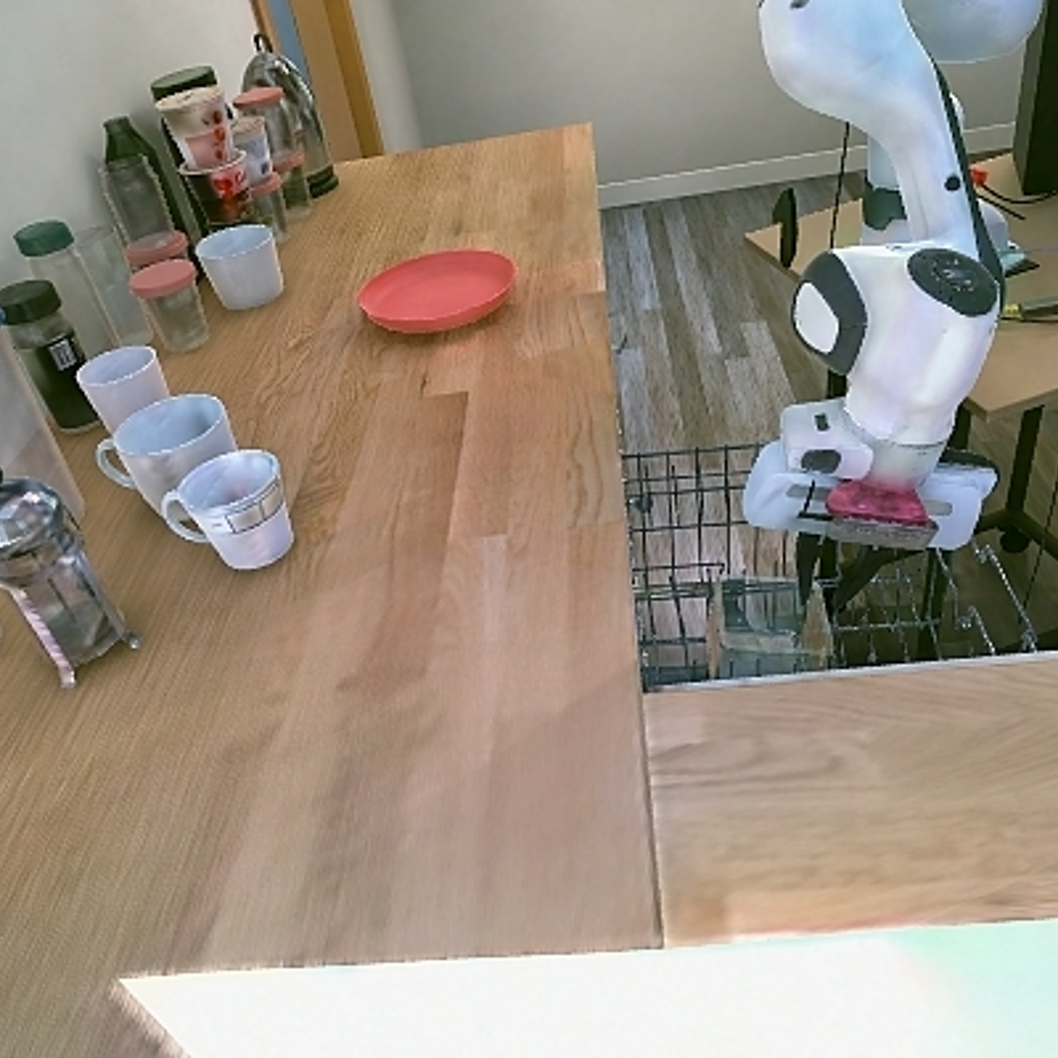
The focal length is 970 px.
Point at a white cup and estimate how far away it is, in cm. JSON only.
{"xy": [242, 532], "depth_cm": 79.9}
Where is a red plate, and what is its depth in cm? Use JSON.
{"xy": [440, 294], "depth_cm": 120.9}
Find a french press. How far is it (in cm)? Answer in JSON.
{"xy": [56, 583], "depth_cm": 71.0}
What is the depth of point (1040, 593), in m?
1.880
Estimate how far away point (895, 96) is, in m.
0.798
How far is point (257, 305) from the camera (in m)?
1.288
